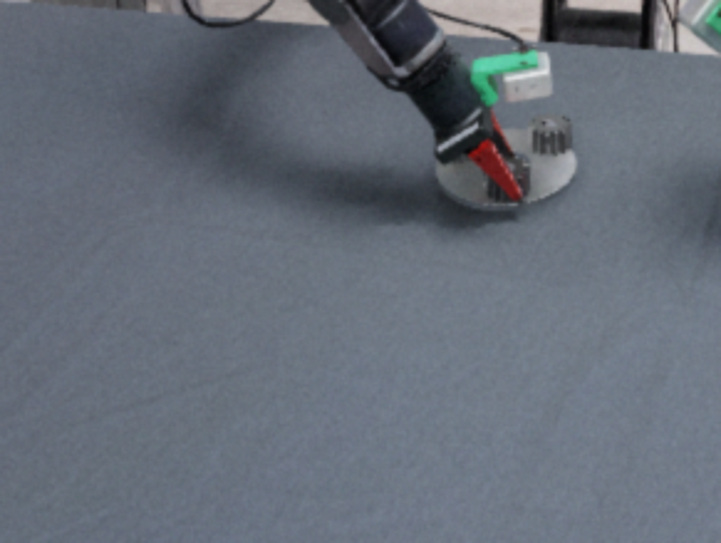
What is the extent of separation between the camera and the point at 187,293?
0.908 metres

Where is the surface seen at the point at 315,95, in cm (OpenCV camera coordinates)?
(-5.0, -20.1, 116.9)

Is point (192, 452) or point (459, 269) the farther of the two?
point (459, 269)

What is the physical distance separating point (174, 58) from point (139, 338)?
537mm

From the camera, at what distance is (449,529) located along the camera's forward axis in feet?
2.198

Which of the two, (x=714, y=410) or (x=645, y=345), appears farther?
(x=645, y=345)

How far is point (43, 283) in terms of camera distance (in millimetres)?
948

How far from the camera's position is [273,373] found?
2.663 feet

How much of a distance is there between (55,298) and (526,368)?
0.426 meters

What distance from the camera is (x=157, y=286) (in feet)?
3.025

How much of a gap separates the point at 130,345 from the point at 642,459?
42.4 cm

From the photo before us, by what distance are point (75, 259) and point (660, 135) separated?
0.581m

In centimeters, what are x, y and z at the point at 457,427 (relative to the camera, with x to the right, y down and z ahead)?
(7.0, 11.2, 73.9)

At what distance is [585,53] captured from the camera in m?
1.169

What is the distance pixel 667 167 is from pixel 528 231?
0.166 meters

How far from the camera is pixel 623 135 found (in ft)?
3.342

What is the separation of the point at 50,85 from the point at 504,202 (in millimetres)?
638

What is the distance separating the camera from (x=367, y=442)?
0.740 m

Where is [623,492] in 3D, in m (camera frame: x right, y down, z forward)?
(0.175, 0.146, 0.672)

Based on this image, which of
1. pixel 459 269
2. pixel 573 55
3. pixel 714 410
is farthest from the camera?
pixel 573 55

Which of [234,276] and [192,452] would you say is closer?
[192,452]

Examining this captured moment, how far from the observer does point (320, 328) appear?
0.846 meters

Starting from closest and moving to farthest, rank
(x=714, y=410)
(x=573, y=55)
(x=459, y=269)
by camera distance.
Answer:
(x=714, y=410) < (x=459, y=269) < (x=573, y=55)
